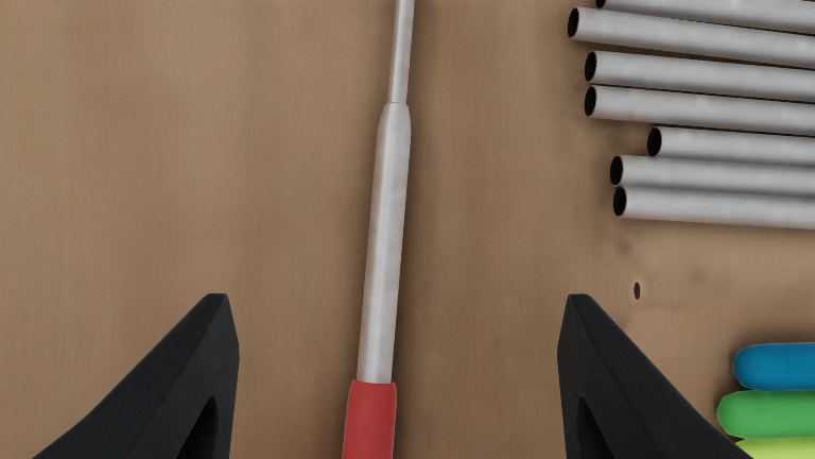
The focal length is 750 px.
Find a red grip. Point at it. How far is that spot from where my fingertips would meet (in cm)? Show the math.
Where the fingertips would meet: pixel (398, 322), depth ≈ 11.6 cm
Red grip: pixel (377, 434), depth ≈ 19.4 cm
Forward = object depth − fingertip depth = 19.4 − 11.6 = 7.8 cm
Right of the fingertips ≈ -0.6 cm
Down from the fingertips ≈ 3.8 cm
Straight-line distance = √(forward² + right² + down²) = √(7.8² + (-0.6)² + 3.8²) = 8.7 cm
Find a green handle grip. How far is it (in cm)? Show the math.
Location: (759, 420)
Opposite edges: (766, 391), (766, 438)
Apparent size = 438 − 391 = 47 px
Actual size ≈ 1.3 cm
Distance = focal length × actual size / apparent size = 750 × 1.3 / 47 = 20.7 cm
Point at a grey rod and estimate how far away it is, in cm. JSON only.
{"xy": [375, 352], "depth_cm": 19.8}
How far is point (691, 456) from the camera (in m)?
0.07
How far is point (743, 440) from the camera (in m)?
0.22
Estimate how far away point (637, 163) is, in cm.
21.5
